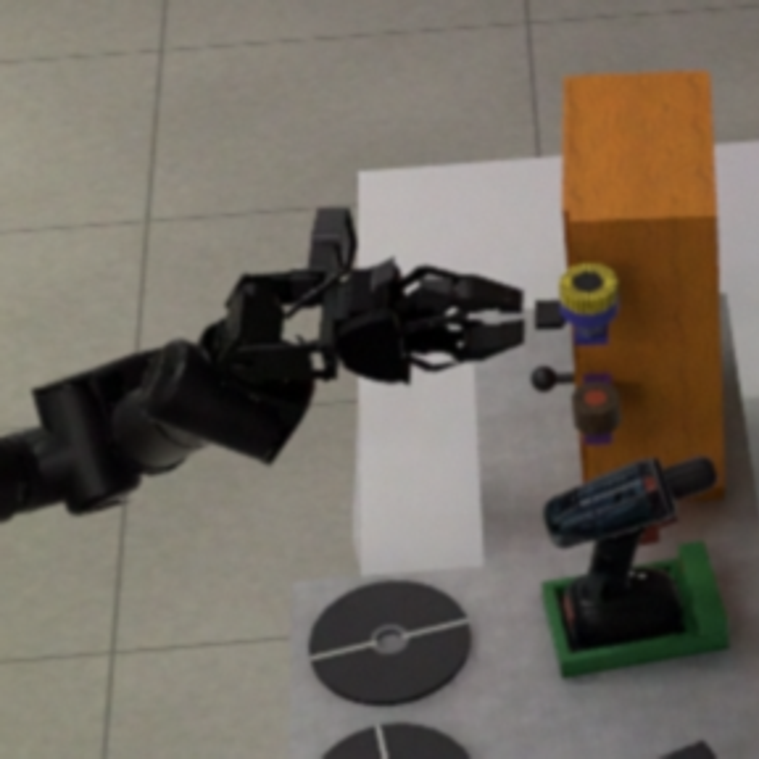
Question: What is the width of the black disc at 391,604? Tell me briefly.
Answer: About 0.14m, judging by the image.

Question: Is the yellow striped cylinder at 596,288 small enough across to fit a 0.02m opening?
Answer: No.

